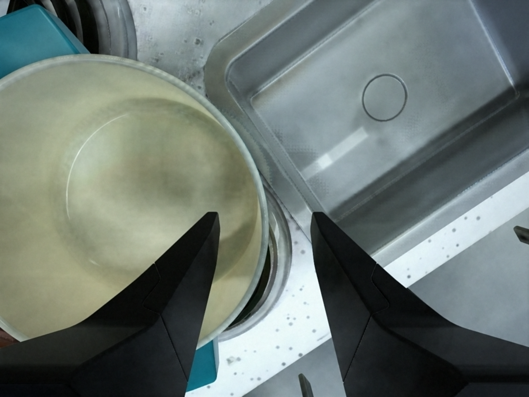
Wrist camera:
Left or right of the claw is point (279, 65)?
right

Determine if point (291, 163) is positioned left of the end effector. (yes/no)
no

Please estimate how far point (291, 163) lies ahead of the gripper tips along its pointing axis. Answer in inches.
about 5.2 in

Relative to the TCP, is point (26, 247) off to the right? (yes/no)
no

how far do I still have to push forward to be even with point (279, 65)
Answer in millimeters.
about 152 mm

